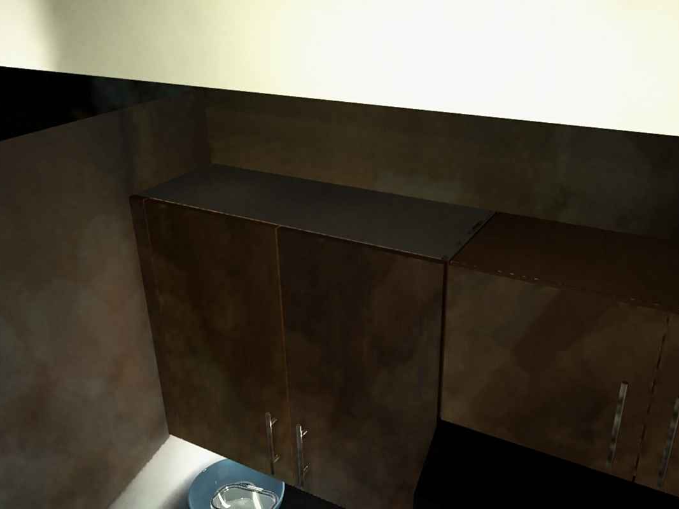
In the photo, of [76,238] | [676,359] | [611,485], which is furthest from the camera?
[76,238]

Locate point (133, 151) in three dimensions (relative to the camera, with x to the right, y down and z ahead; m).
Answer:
(-0.521, -0.260, 1.686)

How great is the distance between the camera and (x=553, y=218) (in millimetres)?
1490

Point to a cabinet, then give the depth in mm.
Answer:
(245, 415), 1799 mm

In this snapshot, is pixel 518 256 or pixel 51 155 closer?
pixel 518 256

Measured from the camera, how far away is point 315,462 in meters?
1.73

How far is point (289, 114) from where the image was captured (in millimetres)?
1750

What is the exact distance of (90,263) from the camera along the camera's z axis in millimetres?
1636

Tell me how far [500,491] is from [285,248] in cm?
68.9

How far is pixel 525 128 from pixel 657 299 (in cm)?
48.4

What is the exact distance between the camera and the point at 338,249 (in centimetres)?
141.9

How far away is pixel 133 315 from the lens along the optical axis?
5.906 feet

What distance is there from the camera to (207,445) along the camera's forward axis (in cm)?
194.4

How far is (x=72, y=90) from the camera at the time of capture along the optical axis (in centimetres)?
214.3

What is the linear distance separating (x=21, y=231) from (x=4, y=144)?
194 mm

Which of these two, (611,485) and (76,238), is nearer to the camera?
(611,485)

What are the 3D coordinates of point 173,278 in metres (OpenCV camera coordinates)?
(-0.432, 0.062, 1.734)

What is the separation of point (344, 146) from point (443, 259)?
515 mm
